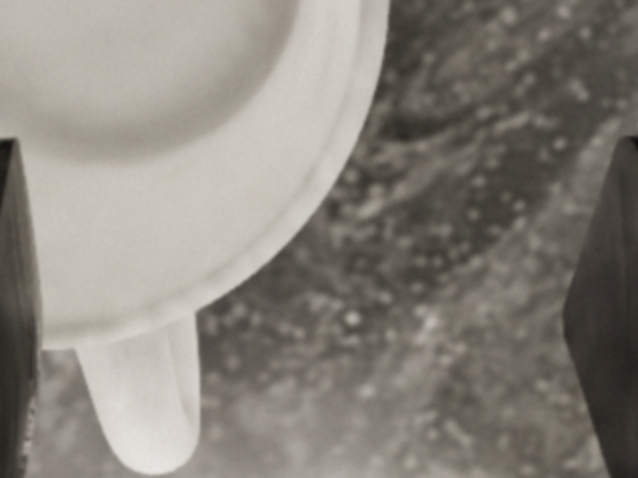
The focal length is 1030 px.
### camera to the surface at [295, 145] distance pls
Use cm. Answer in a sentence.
From the lens, the surface at [295, 145] is about 13cm away.

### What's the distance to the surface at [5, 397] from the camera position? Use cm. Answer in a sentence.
The surface at [5, 397] has a depth from the camera of 6cm.

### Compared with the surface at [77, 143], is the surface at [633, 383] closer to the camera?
Yes

